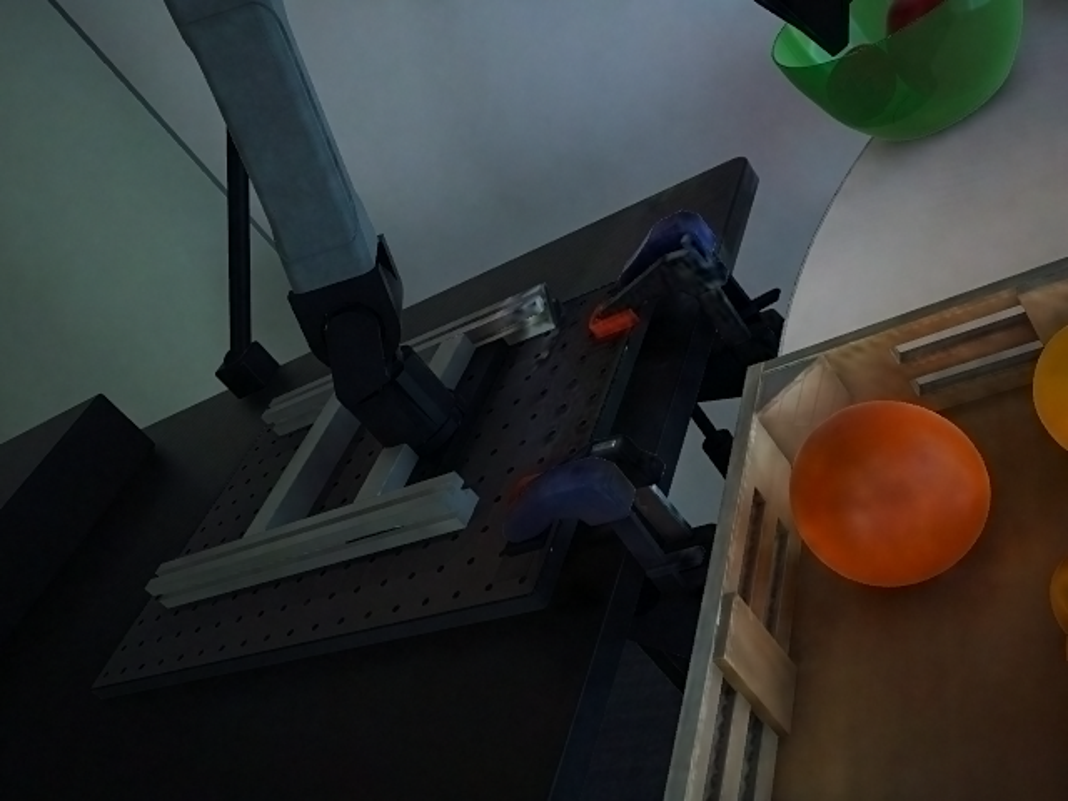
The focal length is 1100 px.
Do you know how wide the orange at (871, 458) is in inches? Round it.
Approx. 3in.
Guess how far the orange at (871, 458) is from the lens. Report lengths in inches. Round it.
Approx. 15in.
